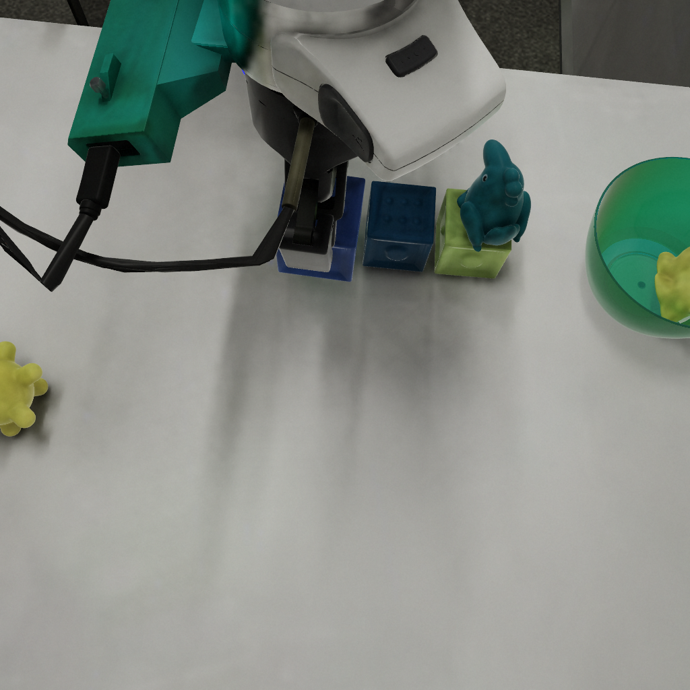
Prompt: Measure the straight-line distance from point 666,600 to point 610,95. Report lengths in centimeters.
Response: 47.0

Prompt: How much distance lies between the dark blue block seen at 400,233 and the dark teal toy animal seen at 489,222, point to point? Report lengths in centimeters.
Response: 7.1

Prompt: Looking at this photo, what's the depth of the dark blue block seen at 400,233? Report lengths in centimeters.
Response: 52.7

